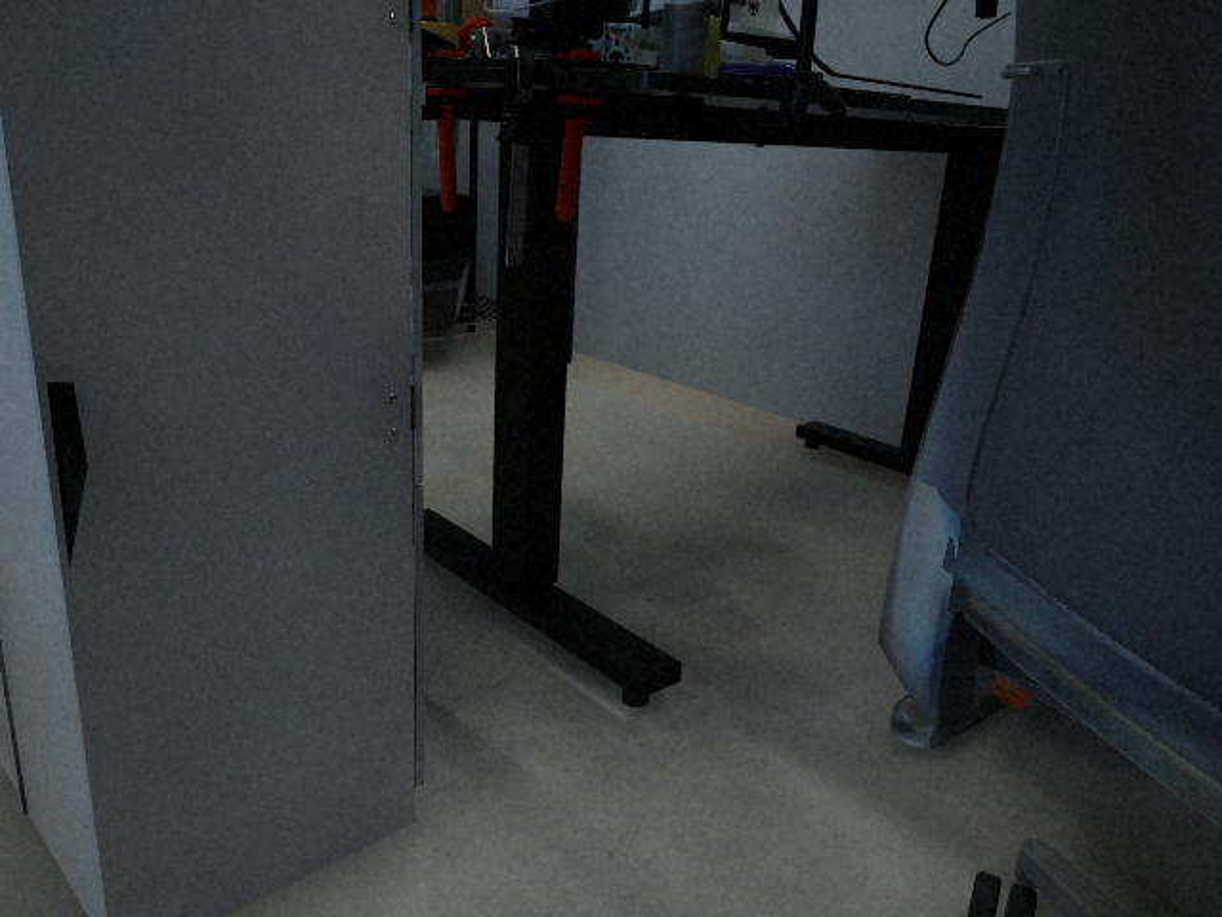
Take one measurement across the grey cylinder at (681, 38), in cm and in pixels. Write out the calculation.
Actual span ≈ 4.3 cm
Endpoints: (662, 37), (708, 40)
Span in the image = √((708 - 662)² + (40 - 37)²) = 46 px
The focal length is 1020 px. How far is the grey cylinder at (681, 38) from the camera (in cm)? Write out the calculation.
Depth = focal length · actual span / span in the image = 1020 · 4.3 / 46 = 95.3 cm
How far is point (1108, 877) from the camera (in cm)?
100.0
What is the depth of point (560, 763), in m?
1.121
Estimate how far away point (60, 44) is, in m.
0.622
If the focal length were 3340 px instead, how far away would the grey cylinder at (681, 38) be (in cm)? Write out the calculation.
Depth = focal length · actual span / span in the image = 3340 · 4.3 / 46 = 312.2 cm
